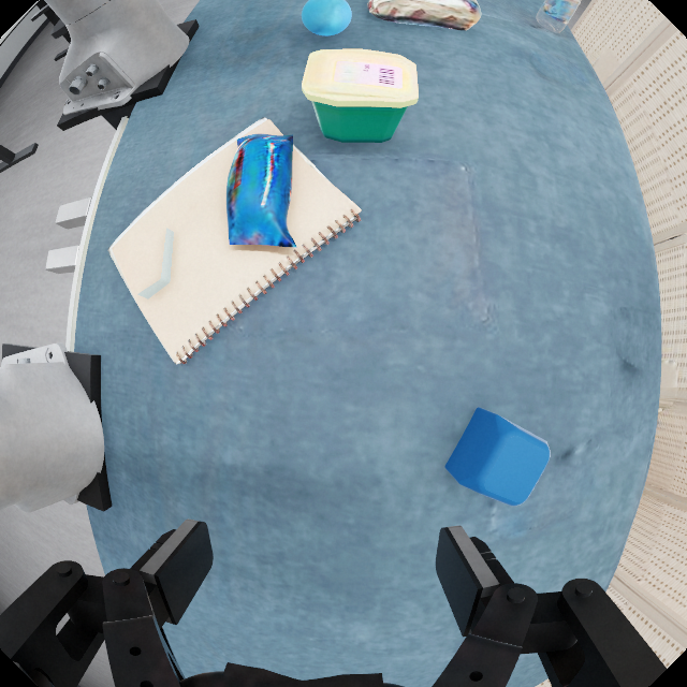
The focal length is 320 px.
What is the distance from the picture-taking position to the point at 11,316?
3.292ft

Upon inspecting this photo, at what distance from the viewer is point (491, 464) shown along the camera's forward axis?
0.200 m

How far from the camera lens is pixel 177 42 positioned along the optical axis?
240mm

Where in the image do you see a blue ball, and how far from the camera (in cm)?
(335, 17), 22.9 cm

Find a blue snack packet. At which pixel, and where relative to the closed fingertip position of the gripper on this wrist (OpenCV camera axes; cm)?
(269, 166), offset (-5.2, -22.0, 12.6)

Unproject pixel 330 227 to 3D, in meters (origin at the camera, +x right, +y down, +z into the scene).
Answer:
(-0.011, -0.097, 0.252)

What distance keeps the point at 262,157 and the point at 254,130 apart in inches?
2.61

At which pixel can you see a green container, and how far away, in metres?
[331,127], 0.242 metres

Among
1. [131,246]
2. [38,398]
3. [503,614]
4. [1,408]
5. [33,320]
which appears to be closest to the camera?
[503,614]

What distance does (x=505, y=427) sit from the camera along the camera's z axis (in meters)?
0.207

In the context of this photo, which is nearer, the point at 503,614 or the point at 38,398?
the point at 503,614

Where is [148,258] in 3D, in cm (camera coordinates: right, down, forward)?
(-18.4, -8.1, 25.3)

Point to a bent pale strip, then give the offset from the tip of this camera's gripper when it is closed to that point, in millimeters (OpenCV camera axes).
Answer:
(167, 246), offset (-148, -161, 141)

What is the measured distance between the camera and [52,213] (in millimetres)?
1018

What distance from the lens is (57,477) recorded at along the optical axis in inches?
7.36

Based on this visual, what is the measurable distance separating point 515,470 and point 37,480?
1.289ft

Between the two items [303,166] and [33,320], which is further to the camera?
[33,320]

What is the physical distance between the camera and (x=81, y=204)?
300mm

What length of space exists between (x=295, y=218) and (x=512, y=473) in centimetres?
26.9

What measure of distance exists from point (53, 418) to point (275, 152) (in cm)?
30.7

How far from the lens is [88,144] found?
1.028m

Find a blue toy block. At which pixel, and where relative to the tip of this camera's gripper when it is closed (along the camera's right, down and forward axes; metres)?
[476, 464], offset (0.107, 0.016, 0.110)
